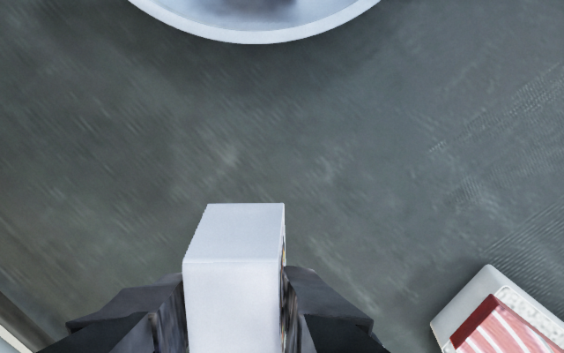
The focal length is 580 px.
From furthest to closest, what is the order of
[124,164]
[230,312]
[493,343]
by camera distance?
[124,164]
[493,343]
[230,312]

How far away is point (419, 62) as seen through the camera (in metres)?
0.222

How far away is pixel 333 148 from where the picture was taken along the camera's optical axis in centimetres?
23.1

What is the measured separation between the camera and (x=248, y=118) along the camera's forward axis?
229mm

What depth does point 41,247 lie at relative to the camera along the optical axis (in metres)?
0.245

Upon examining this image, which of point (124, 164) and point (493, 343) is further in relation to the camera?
point (124, 164)

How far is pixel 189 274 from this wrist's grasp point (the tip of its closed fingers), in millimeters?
23

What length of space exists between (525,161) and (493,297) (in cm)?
5.6

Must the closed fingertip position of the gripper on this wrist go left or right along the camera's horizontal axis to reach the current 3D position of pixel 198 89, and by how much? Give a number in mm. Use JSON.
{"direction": "left", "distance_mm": 22}

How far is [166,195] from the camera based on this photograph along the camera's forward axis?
0.238 meters

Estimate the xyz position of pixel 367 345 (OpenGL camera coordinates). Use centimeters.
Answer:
(1.5, -2.9, -10.0)

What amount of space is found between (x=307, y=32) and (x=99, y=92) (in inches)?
3.90

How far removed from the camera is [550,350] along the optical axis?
21.5 cm

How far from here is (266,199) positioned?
237 mm

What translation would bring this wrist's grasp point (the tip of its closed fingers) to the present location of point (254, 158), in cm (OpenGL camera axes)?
(0.0, 3.8, -8.4)

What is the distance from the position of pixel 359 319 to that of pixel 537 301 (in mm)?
163

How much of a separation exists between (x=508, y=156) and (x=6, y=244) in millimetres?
211

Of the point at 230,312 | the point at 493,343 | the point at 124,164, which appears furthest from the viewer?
the point at 124,164

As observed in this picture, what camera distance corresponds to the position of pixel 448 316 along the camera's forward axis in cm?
23.8

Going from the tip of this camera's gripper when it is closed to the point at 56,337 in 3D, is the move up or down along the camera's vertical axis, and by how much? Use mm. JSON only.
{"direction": "down", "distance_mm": 40}

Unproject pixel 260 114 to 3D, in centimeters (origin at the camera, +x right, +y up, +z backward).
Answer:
(-0.9, 2.5, -22.9)

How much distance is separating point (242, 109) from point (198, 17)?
0.146ft

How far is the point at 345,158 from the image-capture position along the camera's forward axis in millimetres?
232

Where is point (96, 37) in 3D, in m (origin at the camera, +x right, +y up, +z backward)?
(-0.072, 0.054, -0.223)

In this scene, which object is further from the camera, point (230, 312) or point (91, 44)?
point (91, 44)

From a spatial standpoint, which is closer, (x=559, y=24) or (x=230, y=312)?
(x=230, y=312)

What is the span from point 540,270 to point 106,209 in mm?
183
